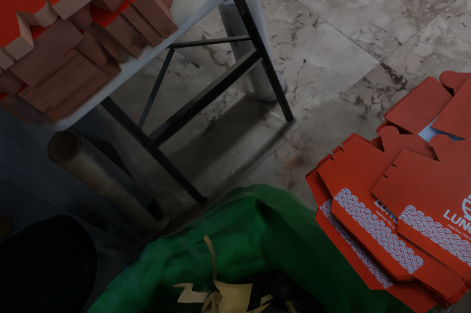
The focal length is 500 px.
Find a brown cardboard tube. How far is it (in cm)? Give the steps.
Pixel: (106, 180)
Opposite edges: (98, 193), (120, 168)
Apparent span = √((120 - 98)² + (193 - 168)²) = 33 px
True span ≈ 9.0 cm
Distance from the camera = focal length · true span / apparent span = 500 · 9.0 / 33 = 136.4 cm
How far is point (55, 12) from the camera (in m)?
0.944
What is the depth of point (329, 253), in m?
1.144
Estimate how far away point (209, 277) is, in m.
1.265
